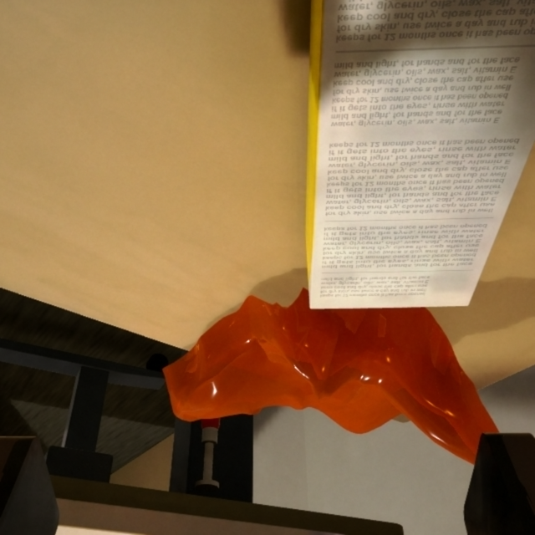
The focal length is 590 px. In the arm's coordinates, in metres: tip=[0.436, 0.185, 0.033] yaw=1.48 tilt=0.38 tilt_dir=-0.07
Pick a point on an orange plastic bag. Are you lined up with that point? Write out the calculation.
Orange plastic bag: at (290, 343)
Going straight down, the gripper lands at: (262, 99)
Offset right in the picture ≈ 0.009 m
Offset up in the picture ≈ -0.087 m
Picture right, in the arm's axes = (cos(yaw), sin(yaw)) = (cos(1.48), sin(1.48)) = (0.091, 0.996)
Picture up, in the arm's axes = (-sin(yaw), cos(yaw)) = (-0.996, 0.091)
Move = offset right × picture right + offset up × picture up = 0.009 × (0.091, 0.996) + (-0.087) × (-0.996, 0.091) = (0.087, 0.001) m
Goal = tip + move = (0.436, 0.185) + (0.087, 0.001) = (0.523, 0.186) m
Length of the move = √(0.087² + 0.001²) = 0.087 m
Lined up (within 0.02 m)? 0.087 ≥ 0.02, so no
